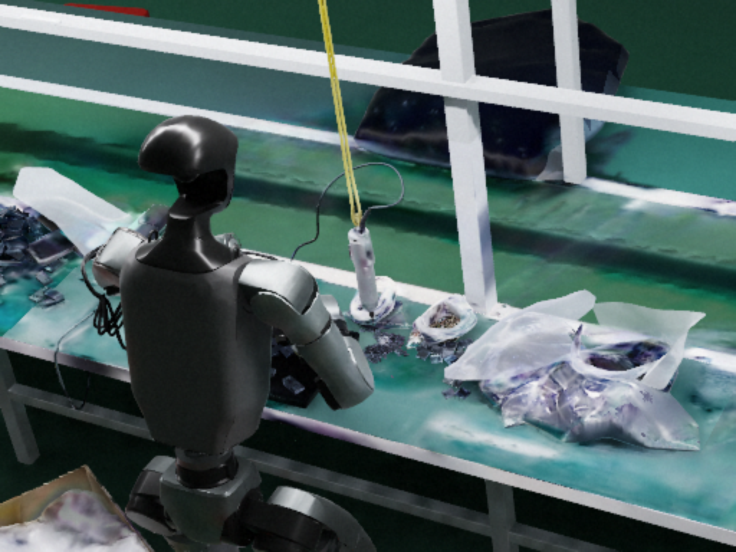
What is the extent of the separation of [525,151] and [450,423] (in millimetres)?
714

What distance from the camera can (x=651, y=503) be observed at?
2376mm

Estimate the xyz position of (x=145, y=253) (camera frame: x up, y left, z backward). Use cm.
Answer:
(3.1, 31.3, -235.5)

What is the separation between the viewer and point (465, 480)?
3.521 m

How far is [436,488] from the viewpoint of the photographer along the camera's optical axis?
11.531 feet

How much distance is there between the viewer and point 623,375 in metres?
2.488

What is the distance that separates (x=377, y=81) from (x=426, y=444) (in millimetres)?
569

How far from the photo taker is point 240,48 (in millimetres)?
2733

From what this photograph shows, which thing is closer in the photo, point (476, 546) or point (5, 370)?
point (476, 546)

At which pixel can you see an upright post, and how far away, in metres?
(477,265), 2.733 metres

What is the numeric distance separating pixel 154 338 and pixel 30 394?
130.8 centimetres

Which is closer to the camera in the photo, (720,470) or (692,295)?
(720,470)

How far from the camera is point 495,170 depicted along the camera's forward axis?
3.103m

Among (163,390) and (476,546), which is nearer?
(163,390)

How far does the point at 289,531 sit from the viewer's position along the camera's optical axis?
247.3 cm

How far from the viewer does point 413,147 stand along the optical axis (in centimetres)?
318.6

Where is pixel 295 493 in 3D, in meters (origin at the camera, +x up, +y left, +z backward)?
(-0.326, 0.109, -2.503)

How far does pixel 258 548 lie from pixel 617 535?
1.082m
